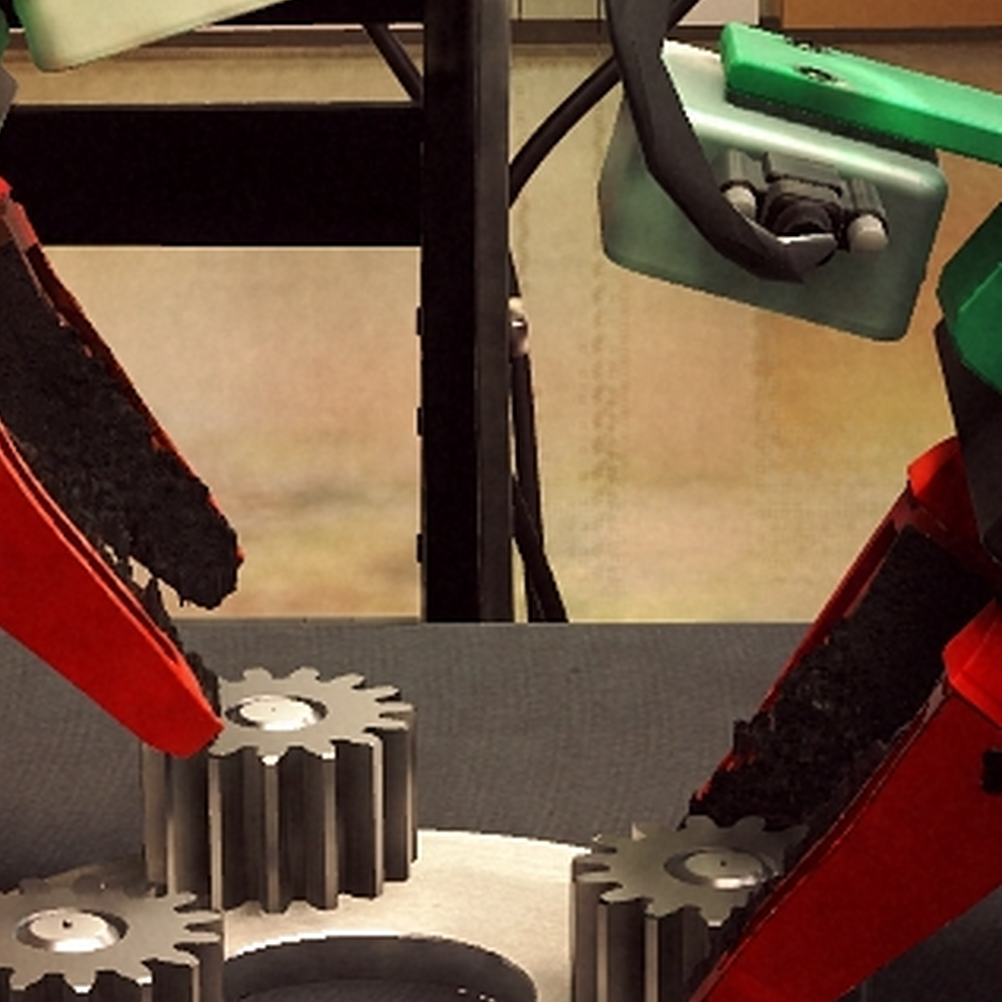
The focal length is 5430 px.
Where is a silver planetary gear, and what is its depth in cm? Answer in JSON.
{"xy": [254, 785], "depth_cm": 81.6}
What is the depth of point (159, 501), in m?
0.82
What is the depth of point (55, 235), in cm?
125.0
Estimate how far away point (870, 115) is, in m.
0.72
